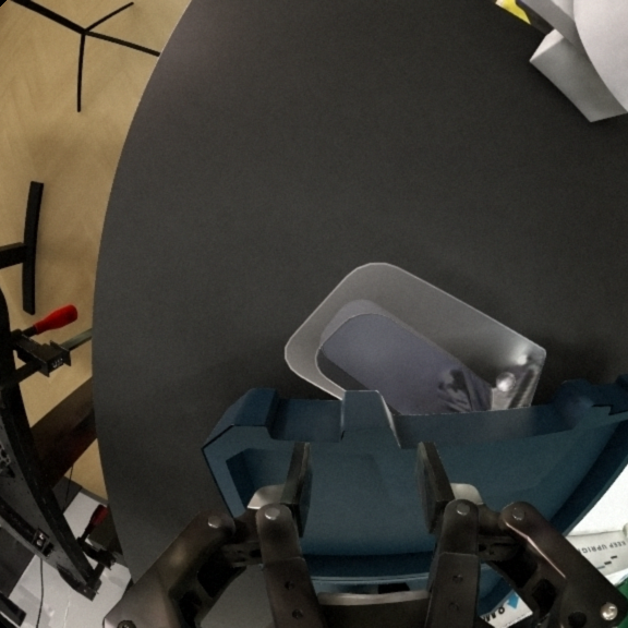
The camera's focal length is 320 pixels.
> For the next grasp on point (3, 374), shift left or shift right?
Left
> To center the gripper on point (135, 456), go left or right?
Left
> Which way should you move, and how far in each direction, so you point directly at point (595, 291)?
21.6 centimeters to the right, then 5.9 centimeters up
> Please estimate how far point (3, 374) lies ahead of the gripper tips along its pointing axis.
About 4.3 centimeters
> Report the depth value at point (595, 291).
About 23.0 centimeters
> Is point (135, 456) still farther away than 7 centimeters along the line the tool tip is pointing?
Yes
> Work out whether, in its camera frame, the gripper shifts up or down to point straight at point (135, 456).
Down
